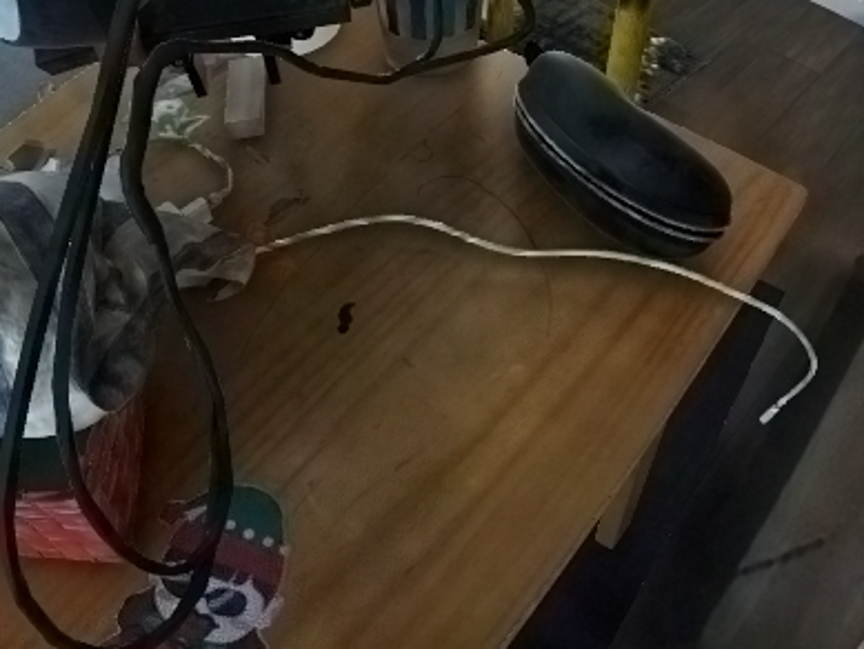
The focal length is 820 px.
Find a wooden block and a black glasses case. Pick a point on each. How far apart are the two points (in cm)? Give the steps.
Wooden block: pixel (238, 94), depth ~ 50.9 cm
Black glasses case: pixel (649, 187), depth ~ 41.6 cm
Difference across the image ~ 27.1 cm
Depth difference = 50.9 - 41.6 = 9.3 cm
Distance = sqrt(difference across the image**2 + depth difference**2) = sqrt(27.1**2 + 9.3**2) = 28.7 cm
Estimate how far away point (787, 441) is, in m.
1.481
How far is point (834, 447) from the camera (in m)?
1.478
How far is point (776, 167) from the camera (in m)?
1.951
